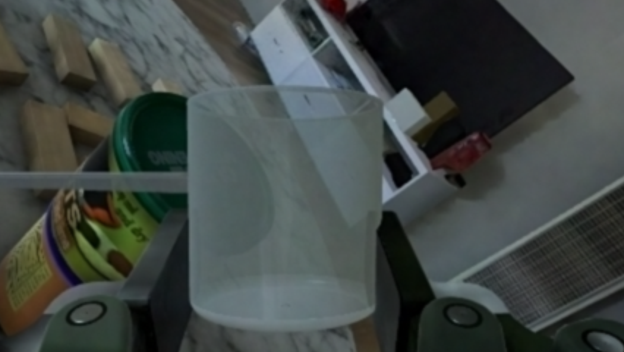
<question>Which object lies further away from the lens, the wooden block at (41, 151) or the white scooper at (298, 192)?</question>
<answer>the wooden block</answer>
<question>Please tell me the depth of the point at (179, 162) as seen from the camera.</question>
<answer>20.4 cm</answer>
<question>So how far away from us is the point at (194, 78) in this picture?</question>
<answer>57.5 cm</answer>
<question>From this vantage point, how far off is the point at (24, 162)?</question>
<answer>30.1 cm</answer>
<question>quick check: the point at (170, 131) or the point at (428, 327) closer to cam?</question>
<answer>the point at (428, 327)</answer>
<question>The white scooper at (298, 192) to the wooden block at (41, 151), how far?</question>
<answer>27.3 cm</answer>
